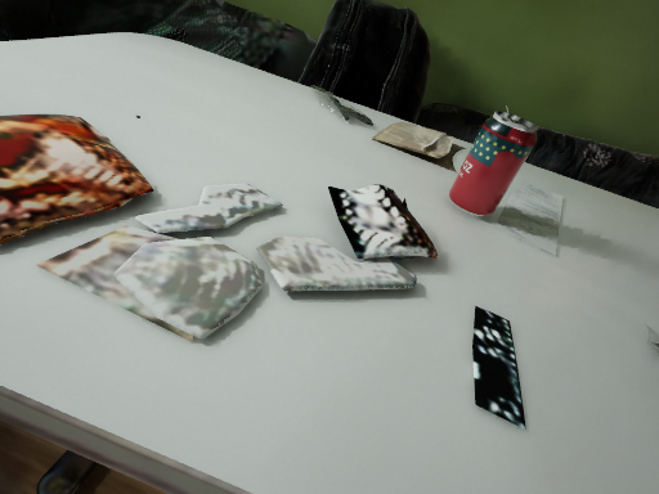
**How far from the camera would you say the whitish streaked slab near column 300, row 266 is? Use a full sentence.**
Measured from the camera, the whitish streaked slab near column 300, row 266 is 30.5 centimeters away.

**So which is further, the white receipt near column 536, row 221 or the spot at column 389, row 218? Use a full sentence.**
Between the white receipt near column 536, row 221 and the spot at column 389, row 218, the one lying at greater depth is the white receipt near column 536, row 221.

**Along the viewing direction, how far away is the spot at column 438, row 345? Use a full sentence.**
The z-distance from the camera to the spot at column 438, row 345 is 28.7 centimeters.

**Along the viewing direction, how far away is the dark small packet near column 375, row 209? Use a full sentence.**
In camera coordinates, the dark small packet near column 375, row 209 has a depth of 38.0 centimeters.

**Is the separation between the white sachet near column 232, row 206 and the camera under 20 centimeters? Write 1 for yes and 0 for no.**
0

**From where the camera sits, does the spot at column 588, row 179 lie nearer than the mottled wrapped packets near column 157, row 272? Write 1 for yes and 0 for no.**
0

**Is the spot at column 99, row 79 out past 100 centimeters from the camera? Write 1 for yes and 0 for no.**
0

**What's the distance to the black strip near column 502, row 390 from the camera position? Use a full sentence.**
The z-distance from the camera to the black strip near column 502, row 390 is 26.5 centimeters.

